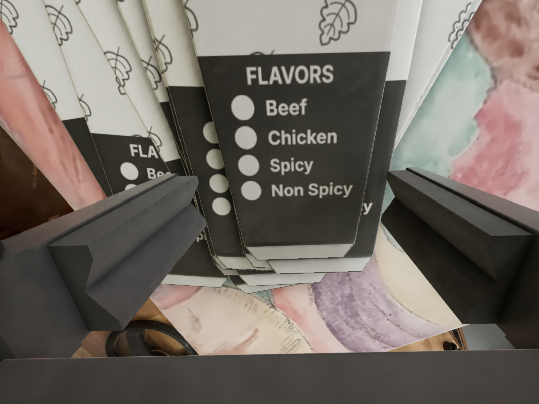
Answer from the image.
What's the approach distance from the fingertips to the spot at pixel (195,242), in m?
Approx. 0.022 m.
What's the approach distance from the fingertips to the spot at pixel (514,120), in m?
Approx. 0.033 m.
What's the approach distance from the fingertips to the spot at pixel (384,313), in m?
Approx. 0.032 m.
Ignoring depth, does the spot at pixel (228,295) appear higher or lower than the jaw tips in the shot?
The spot at pixel (228,295) is lower in the shot.
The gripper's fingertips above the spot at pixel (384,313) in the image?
Yep.
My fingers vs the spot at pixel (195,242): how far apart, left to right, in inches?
Just about 2.2 in to the left.
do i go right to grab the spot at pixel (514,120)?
yep
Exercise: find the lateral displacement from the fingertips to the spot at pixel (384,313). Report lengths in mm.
Probably 66 mm to the right.
